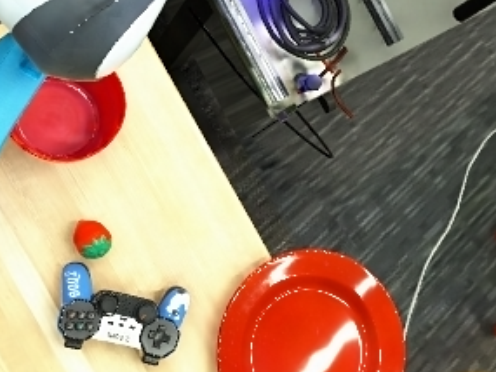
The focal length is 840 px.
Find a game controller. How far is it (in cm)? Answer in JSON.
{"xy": [150, 322], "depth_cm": 96.9}
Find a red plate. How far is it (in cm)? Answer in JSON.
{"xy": [288, 331], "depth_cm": 107.3}
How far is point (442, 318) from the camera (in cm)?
227.6
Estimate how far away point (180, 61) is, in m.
2.040
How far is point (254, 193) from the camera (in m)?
2.144
